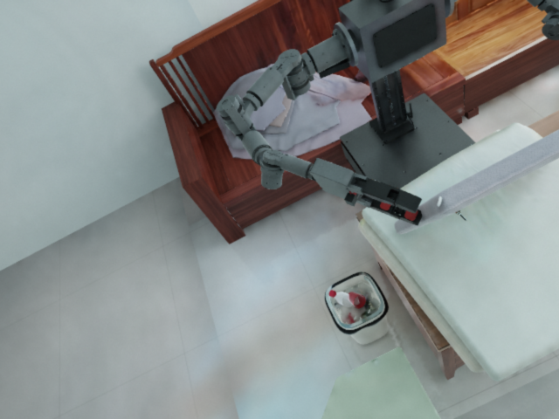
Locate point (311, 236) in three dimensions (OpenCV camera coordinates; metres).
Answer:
(0.187, 0.162, 2.640)

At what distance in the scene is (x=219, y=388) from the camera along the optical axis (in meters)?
2.293

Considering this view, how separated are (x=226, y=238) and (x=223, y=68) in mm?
1050

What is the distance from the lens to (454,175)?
1.772 metres

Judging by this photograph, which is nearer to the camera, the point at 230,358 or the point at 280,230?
the point at 230,358

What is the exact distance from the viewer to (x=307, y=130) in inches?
102.64

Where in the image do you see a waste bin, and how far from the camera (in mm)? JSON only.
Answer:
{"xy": [364, 320], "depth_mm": 1943}

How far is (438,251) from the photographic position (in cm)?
162.6

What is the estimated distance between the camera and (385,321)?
2049 millimetres

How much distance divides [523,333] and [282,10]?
2122 millimetres

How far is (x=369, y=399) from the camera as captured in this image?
66.61 inches

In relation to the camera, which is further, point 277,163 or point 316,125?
point 316,125

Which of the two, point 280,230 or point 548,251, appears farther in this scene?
point 280,230

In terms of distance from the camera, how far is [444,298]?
1523 millimetres

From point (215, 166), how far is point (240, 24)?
83.8cm

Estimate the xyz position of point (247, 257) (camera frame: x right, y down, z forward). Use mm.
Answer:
(-192, 287, 2712)

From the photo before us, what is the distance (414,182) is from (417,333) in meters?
0.763

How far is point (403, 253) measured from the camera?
1.674 meters
